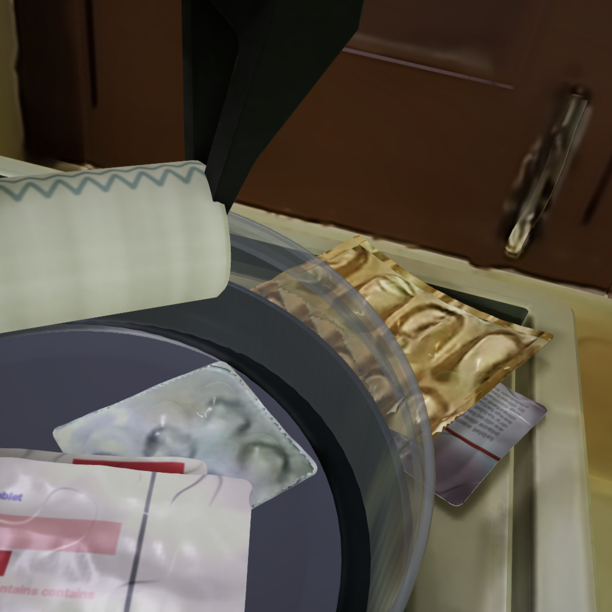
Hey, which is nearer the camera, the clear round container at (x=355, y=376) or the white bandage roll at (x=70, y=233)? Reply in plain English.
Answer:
Between the white bandage roll at (x=70, y=233) and the clear round container at (x=355, y=376), the nearer to the camera turns out to be the white bandage roll.
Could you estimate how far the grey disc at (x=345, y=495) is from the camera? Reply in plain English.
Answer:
The camera sees the grey disc at (x=345, y=495) at a depth of 222 mm.
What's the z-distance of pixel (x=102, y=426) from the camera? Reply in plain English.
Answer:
The distance between the lens and pixel (x=102, y=426) is 227 mm.
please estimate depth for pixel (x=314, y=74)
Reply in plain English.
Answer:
The depth at pixel (x=314, y=74) is 146 mm.
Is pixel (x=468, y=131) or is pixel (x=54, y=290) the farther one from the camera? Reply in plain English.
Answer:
Comparing pixel (x=54, y=290) and pixel (x=468, y=131), the more distant object is pixel (x=468, y=131).
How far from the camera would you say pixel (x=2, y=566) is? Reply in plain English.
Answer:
Pixel (x=2, y=566) has a depth from the camera of 165 mm.
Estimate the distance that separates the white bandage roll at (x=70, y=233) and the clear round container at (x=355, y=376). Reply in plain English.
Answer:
Taking depth into account, the white bandage roll at (x=70, y=233) and the clear round container at (x=355, y=376) are 96 mm apart.
